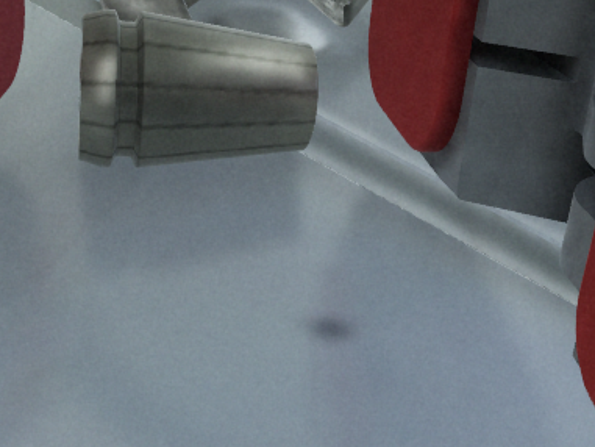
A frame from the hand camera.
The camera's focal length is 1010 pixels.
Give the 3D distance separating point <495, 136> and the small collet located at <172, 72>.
0.047 m
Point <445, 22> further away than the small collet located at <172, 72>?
no
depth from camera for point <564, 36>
0.105 m
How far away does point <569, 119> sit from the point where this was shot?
0.108 m
